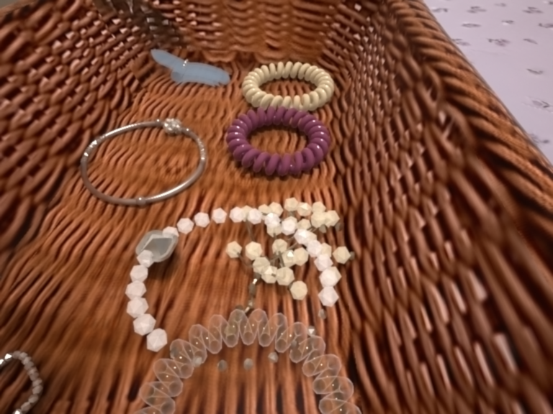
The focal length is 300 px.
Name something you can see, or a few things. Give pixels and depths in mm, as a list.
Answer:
- thin silver bracelet (171,126): 155 mm
- cream coil hair tie (250,92): 172 mm
- purple coil hair tie (315,154): 139 mm
- white bead bracelet (144,323): 80 mm
- light blue hair clip (198,75): 189 mm
- clear coil hair tie (336,400): 73 mm

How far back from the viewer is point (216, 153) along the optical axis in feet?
0.491

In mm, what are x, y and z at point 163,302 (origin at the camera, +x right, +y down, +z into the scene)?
(-38, 32, 99)

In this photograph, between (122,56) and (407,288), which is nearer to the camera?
(407,288)

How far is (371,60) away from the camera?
0.159 m

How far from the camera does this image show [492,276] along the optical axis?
0.060m

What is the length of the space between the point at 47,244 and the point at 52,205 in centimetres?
2.1

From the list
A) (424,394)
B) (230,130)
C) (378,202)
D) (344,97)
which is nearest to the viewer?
(424,394)

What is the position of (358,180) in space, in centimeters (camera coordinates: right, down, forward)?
(3.4, -1.1, 12.3)

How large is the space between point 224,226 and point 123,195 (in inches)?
1.95

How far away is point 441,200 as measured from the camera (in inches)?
3.07

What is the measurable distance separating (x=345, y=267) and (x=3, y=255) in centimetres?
12.5

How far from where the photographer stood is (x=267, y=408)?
0.079m

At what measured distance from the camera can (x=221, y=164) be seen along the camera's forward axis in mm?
144

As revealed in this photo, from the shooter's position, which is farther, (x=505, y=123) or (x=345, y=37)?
(x=345, y=37)

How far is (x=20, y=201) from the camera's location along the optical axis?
0.118m

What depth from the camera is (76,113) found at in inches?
5.81

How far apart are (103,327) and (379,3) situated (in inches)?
8.04
